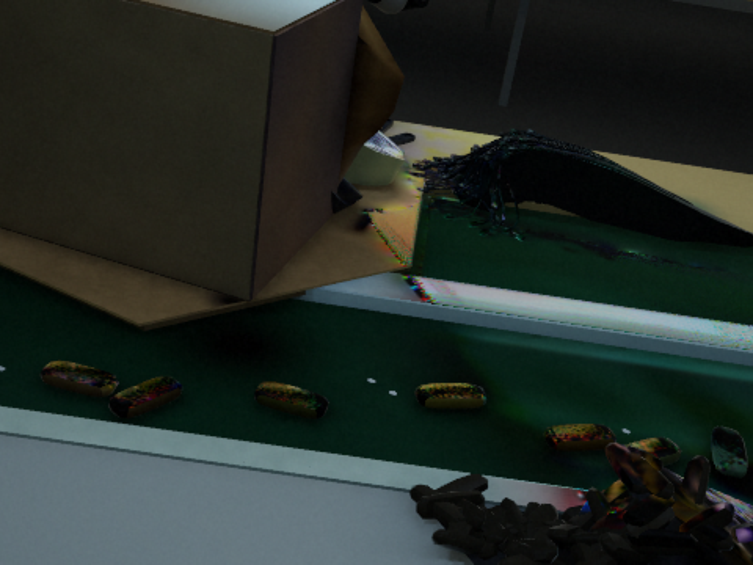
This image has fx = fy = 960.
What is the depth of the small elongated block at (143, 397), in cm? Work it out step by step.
Physical size ~ 9.1 cm
Endpoints: (112, 411), (178, 382)
Size in the image = sqrt((178 - 112)**2 + (411 - 382)**2) = 72 px
Distance from the camera = focal length * physical size / size in the image = 960 * 9.1 / 72 = 121.3 cm
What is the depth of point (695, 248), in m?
1.807
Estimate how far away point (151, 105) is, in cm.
128.4
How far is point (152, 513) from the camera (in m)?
1.015
